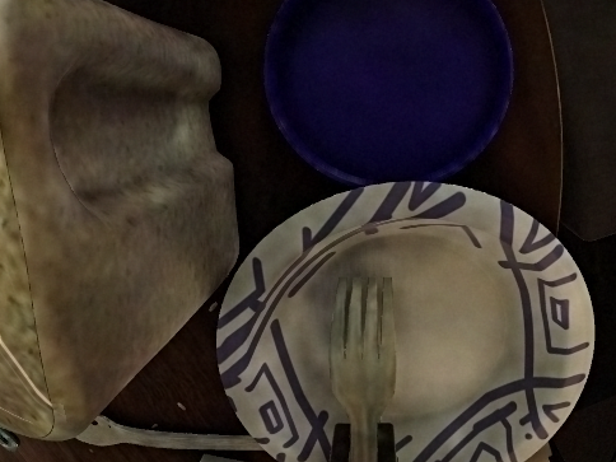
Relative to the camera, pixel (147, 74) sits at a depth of 11 cm.
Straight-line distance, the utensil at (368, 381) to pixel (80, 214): 12 cm.
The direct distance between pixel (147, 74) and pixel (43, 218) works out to 7 cm.
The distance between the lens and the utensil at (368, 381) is 15 cm.
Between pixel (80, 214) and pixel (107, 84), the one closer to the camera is pixel (80, 214).
